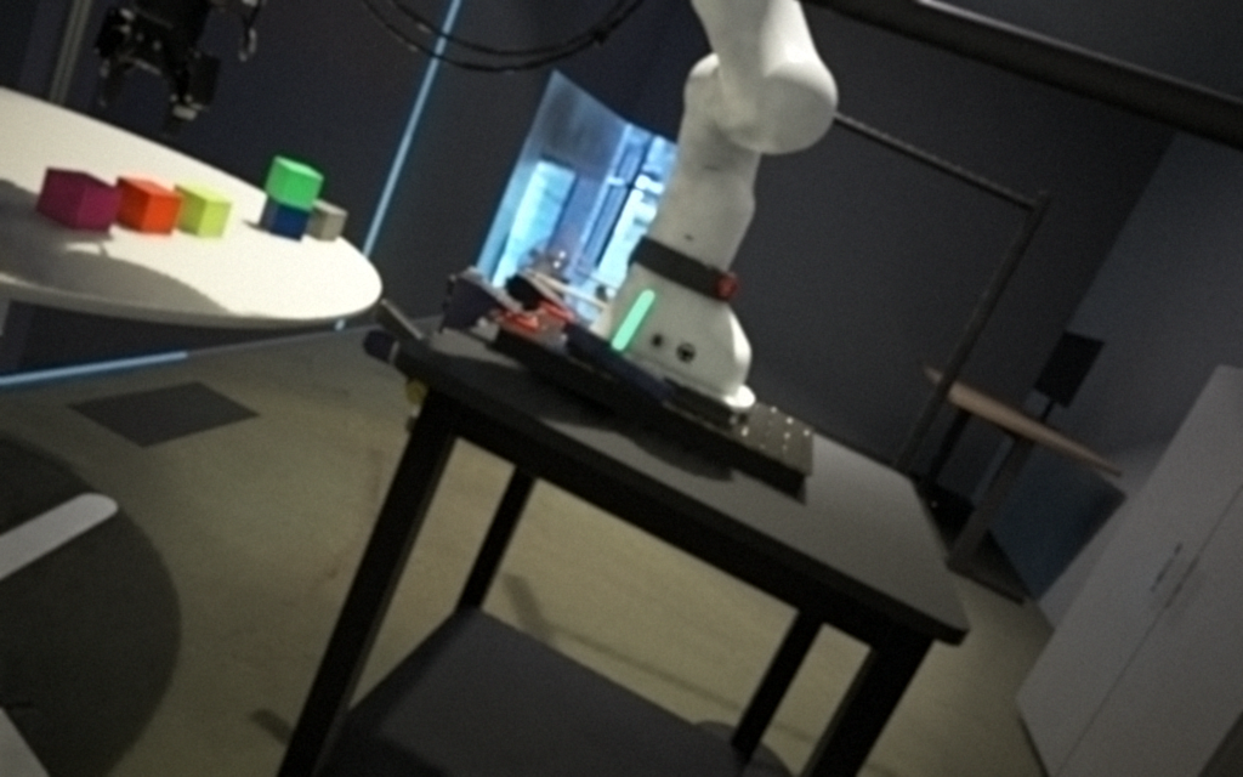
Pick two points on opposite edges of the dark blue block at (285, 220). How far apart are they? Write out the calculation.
Actual size ≈ 7.0 cm
Opposite edges: (261, 211), (306, 228)
Size in pixels = √((306 - 261)² + (228 - 211)²) = 48 px
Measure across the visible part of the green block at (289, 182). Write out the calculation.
Actual size ≈ 7.2 cm
Opposite edges: (269, 176), (316, 192)
Size in pixels = √((316 - 269)² + (192 - 176)²) = 50 px
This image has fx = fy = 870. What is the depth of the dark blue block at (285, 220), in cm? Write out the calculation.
Depth = focal length × actual size / size in pixels = 870 × 7.0 / 48 = 126.9 cm
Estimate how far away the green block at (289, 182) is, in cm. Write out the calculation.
Depth = focal length × actual size / size in pixels = 870 × 7.2 / 50 = 125.3 cm
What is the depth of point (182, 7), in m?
0.927
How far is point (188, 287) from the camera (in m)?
0.914
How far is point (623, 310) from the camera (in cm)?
103.0
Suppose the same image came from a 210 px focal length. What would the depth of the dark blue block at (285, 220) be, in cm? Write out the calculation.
Depth = focal length × actual size / size in pixels = 210 × 7.0 / 48 = 30.6 cm
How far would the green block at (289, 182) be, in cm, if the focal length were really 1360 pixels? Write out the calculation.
Depth = focal length × actual size / size in pixels = 1360 × 7.2 / 50 = 195.8 cm
